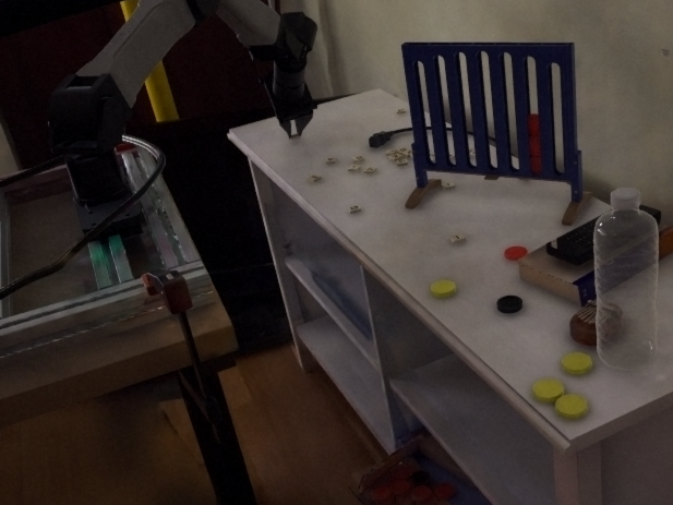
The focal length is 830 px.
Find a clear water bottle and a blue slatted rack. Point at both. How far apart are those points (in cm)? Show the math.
Clear water bottle: pixel (638, 256), depth ≈ 81.2 cm
Blue slatted rack: pixel (452, 50), depth ≈ 118.6 cm
Offset across the image ≈ 35.1 cm
Depth offset = 118.6 − 81.2 = 37.4 cm
Total distance = √(offset across the image² + depth offset²) = √(35.1² + 37.4²) = 51.3 cm
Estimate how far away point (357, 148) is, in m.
1.57
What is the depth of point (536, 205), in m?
1.26
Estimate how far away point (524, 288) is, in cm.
106.2
